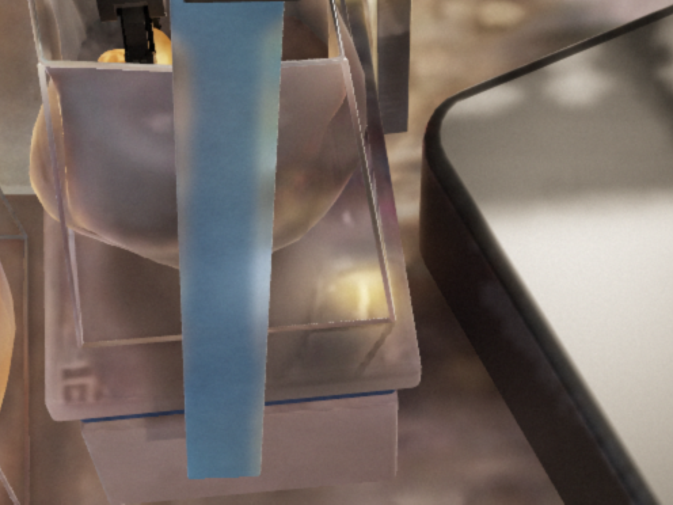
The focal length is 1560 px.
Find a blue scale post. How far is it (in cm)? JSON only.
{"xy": [217, 208], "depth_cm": 112.6}
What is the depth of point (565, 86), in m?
1.586
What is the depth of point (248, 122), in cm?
104.5
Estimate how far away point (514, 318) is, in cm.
148.5
